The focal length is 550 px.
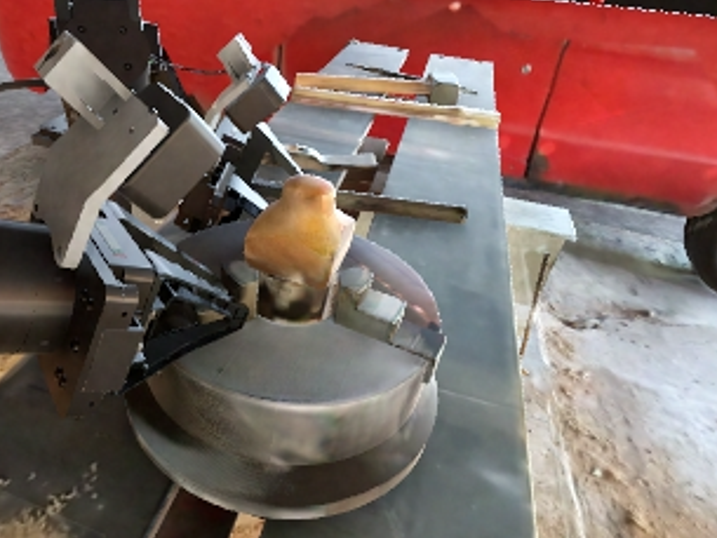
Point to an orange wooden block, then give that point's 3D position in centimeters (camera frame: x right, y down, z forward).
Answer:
[302,243], at (-3.2, -1.2, 28.1)

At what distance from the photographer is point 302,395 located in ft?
0.859

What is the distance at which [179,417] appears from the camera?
281 millimetres

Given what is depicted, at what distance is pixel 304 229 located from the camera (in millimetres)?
283

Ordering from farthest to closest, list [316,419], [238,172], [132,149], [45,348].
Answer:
[238,172] → [316,419] → [45,348] → [132,149]

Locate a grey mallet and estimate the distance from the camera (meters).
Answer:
(445, 83), 0.971 meters

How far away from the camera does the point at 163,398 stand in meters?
0.286

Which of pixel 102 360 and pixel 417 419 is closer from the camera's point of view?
pixel 102 360

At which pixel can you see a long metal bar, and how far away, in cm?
(457, 214), 61.5 cm

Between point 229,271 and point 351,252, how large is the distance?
0.109m

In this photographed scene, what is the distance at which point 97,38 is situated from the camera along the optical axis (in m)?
0.335

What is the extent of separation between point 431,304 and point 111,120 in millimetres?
214

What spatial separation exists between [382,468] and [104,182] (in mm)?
211

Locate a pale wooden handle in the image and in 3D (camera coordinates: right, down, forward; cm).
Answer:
(480, 120), at (18.0, -23.1, 92.1)

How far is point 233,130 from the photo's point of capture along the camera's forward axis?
0.447 m

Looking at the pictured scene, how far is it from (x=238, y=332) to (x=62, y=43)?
0.161 meters

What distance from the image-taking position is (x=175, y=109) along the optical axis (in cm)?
19.9

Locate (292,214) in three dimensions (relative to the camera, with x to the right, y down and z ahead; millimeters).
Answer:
(-37, -27, 285)

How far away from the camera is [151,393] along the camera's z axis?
300mm

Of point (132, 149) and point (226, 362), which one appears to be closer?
point (132, 149)

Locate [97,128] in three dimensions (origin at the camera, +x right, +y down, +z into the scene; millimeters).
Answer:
(-104, -55, 202)
